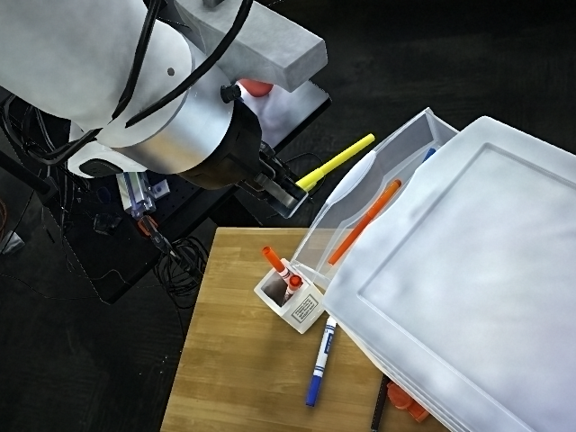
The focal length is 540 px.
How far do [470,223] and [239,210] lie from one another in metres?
0.767

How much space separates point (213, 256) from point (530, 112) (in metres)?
1.277

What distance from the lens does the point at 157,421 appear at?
173.7 centimetres

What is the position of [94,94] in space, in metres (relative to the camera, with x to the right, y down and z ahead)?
(-0.101, -0.064, 0.290)

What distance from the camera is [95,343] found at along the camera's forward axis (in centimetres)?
197.2

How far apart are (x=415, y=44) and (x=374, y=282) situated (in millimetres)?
1765

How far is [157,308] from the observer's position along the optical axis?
1.946m

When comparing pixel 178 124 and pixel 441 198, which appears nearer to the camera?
pixel 178 124

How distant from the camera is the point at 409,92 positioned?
199.0cm

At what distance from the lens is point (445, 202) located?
55.1 centimetres

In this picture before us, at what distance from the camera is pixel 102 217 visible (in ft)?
3.638

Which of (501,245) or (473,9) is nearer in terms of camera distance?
(501,245)

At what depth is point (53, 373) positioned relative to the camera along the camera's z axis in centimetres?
197.6

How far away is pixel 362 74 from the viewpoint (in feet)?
6.952

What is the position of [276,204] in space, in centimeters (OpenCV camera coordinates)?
(-0.9, -0.9, 43.5)

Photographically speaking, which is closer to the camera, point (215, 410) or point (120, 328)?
point (215, 410)

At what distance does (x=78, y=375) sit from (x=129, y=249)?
1077 millimetres
